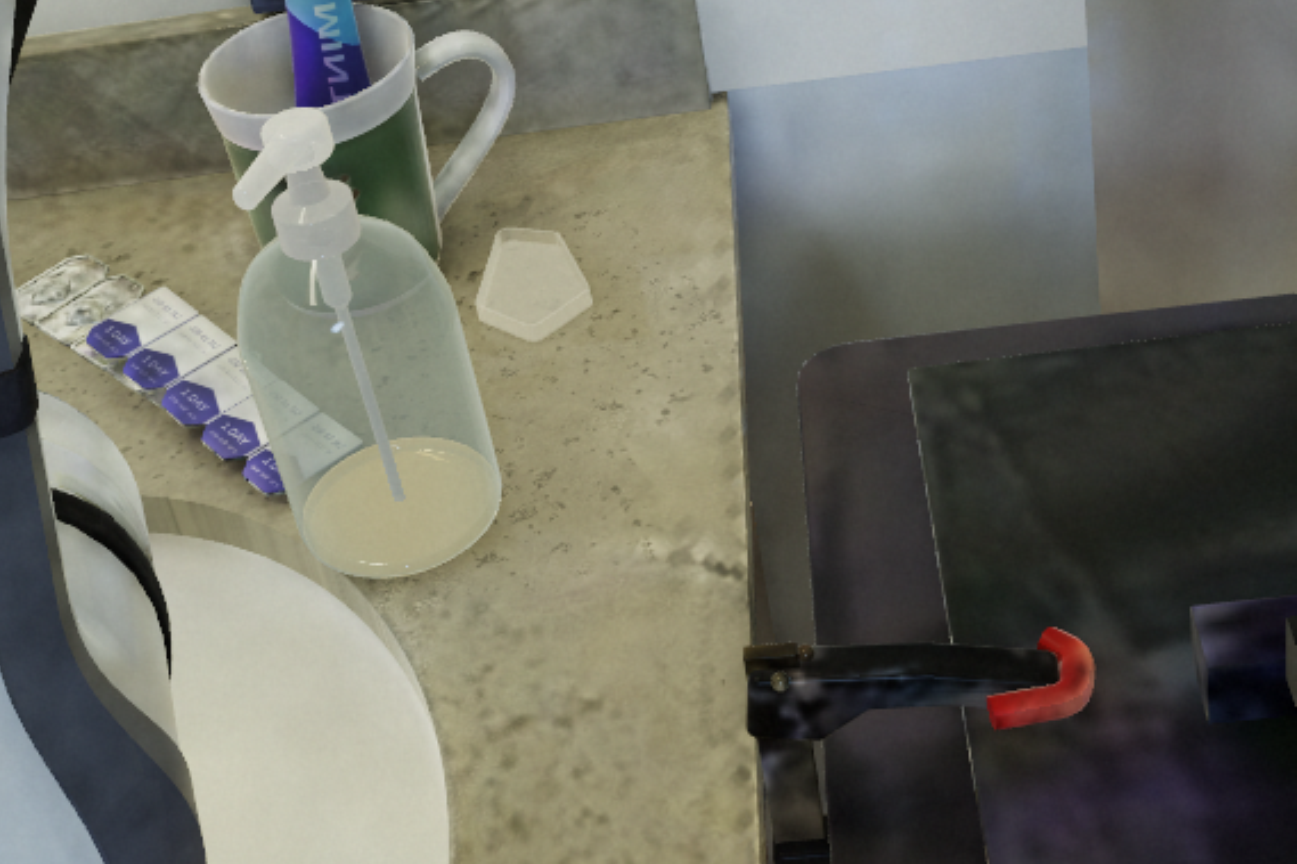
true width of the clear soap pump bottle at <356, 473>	7.6 centimetres.
